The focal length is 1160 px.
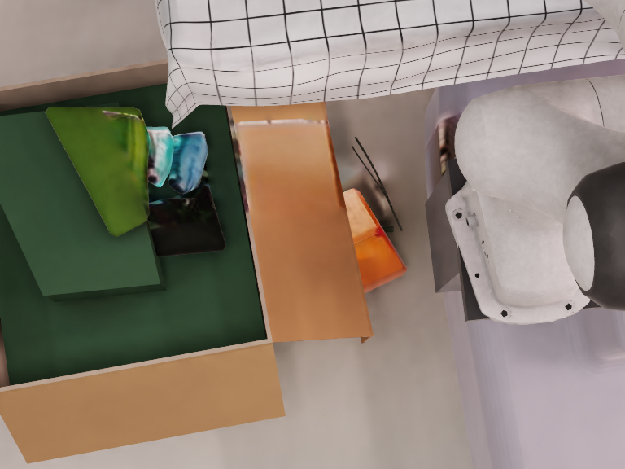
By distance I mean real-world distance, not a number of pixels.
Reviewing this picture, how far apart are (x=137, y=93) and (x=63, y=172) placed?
0.190 metres

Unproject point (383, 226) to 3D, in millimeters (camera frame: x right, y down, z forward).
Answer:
(129, -14, 2103)

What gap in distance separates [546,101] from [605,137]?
0.280 feet

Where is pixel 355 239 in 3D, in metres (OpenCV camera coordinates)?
(0.075, 0.009, 2.020)

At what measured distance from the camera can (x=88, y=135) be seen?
1.640 metres

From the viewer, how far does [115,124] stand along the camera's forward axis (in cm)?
164.2

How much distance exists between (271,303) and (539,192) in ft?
2.200

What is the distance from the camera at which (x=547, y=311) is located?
4.649 ft

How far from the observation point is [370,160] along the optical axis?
2.128 m

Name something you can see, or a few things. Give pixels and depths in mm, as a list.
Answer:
- blue packet (184, 162): 1693 mm

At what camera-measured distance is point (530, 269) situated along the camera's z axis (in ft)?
4.430

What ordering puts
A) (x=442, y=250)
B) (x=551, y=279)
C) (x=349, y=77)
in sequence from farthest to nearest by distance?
(x=442, y=250), (x=349, y=77), (x=551, y=279)

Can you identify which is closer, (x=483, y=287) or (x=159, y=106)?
(x=483, y=287)

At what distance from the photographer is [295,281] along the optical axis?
1.668m

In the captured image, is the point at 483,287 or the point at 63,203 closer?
the point at 483,287

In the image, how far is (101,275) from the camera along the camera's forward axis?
64.76 inches

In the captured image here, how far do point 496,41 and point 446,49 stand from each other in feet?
0.232

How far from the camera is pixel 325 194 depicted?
5.623 feet
